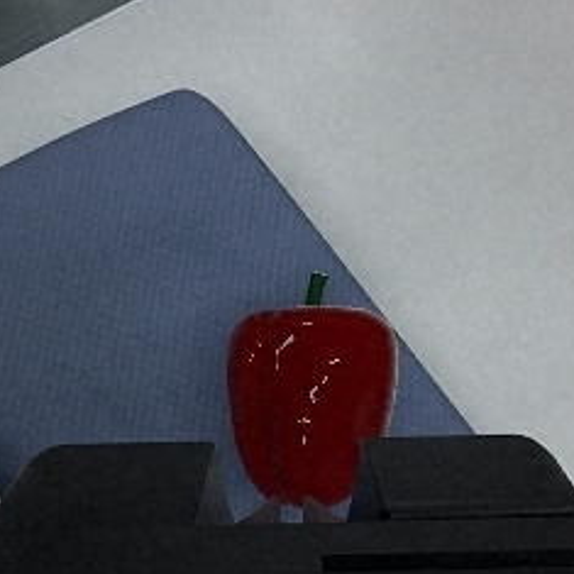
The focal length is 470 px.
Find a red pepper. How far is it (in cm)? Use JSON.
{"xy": [308, 443], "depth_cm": 18.1}
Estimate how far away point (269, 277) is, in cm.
26.6
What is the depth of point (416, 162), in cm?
34.0
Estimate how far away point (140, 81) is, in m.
0.357
